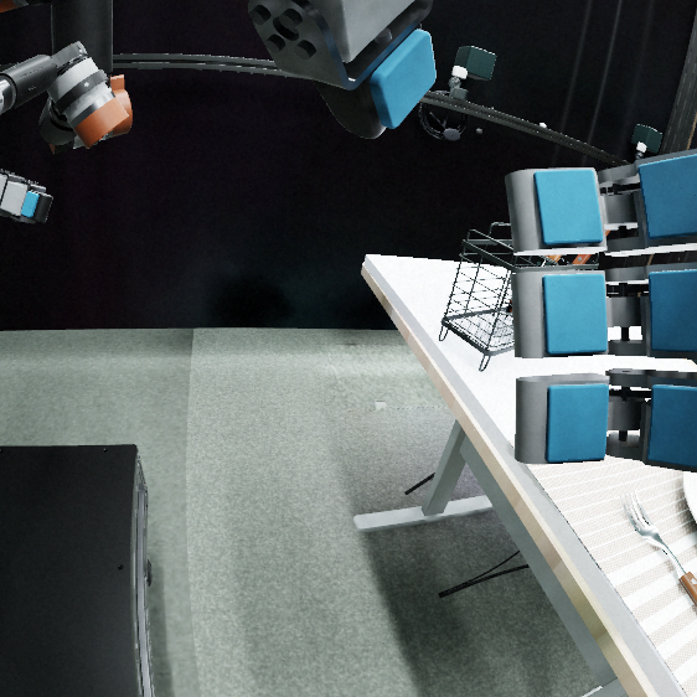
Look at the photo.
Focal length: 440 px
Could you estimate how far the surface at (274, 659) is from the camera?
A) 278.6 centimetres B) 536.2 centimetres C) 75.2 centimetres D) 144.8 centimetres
C)

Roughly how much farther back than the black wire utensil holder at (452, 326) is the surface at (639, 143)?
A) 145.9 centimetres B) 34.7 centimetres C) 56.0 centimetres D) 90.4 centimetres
D)

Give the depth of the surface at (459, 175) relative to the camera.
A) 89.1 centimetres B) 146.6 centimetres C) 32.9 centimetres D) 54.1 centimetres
B)

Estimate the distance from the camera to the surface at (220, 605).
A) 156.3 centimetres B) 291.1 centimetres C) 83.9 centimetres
C)

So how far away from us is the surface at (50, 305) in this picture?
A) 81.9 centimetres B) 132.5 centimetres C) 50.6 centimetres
B)

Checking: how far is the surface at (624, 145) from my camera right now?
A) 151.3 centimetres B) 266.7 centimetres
A)

